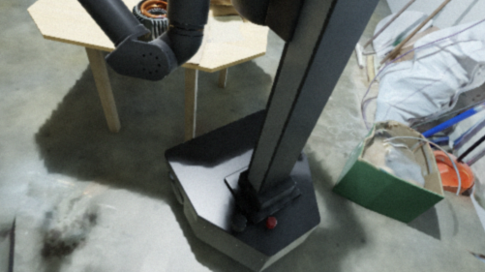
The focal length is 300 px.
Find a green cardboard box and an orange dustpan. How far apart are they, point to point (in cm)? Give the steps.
Green cardboard box: at (403, 172), depth: about 147.7 cm
Orange dustpan: at (464, 171), depth: about 174.8 cm
Offset across the image: about 52.3 cm
Depth offset = 174.8 - 147.7 = 27.1 cm
Straight-line distance = sqrt(offset across the image^2 + depth offset^2) = sqrt(52.3^2 + 27.1^2) = 58.9 cm
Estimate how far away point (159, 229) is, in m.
1.373
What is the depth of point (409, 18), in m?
2.421
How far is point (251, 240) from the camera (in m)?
1.105
